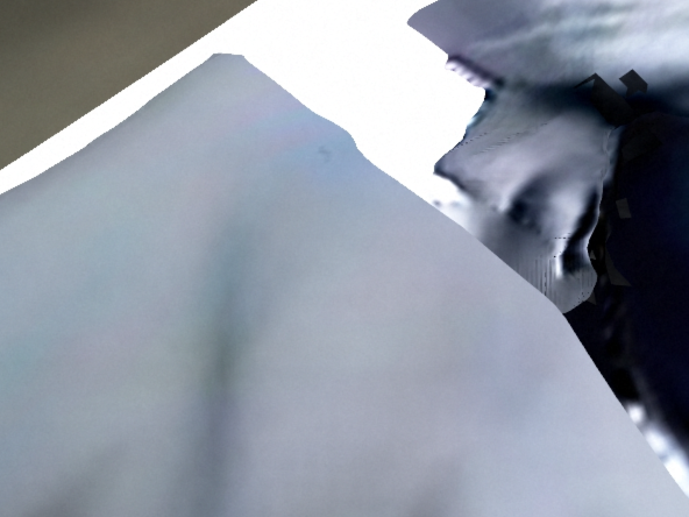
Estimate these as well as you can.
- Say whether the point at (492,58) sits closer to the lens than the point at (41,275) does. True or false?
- false
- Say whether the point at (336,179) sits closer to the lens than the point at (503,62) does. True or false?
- true
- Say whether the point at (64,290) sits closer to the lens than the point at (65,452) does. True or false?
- false
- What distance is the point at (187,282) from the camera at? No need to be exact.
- 0.17 m
